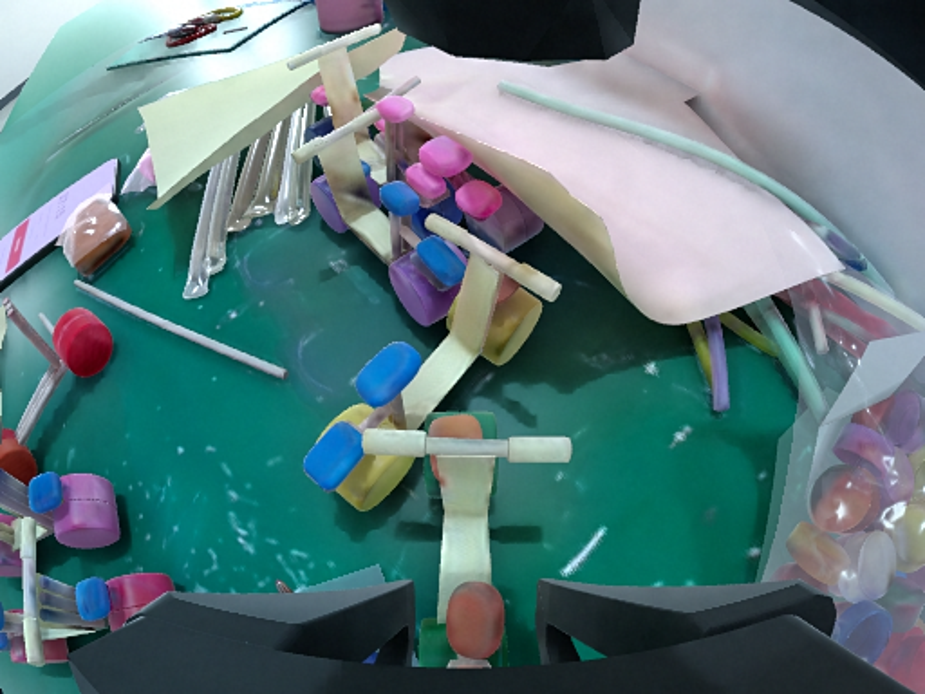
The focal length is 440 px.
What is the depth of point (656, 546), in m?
0.154
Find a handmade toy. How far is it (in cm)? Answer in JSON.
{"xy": [465, 638], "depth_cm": 9.1}
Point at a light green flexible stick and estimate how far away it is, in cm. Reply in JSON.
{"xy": [774, 188], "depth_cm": 19.2}
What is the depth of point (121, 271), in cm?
22.4
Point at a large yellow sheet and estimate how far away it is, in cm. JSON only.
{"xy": [199, 121], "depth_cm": 27.0}
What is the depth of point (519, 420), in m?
0.182
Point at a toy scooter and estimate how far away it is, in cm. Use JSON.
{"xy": [400, 373], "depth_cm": 12.8}
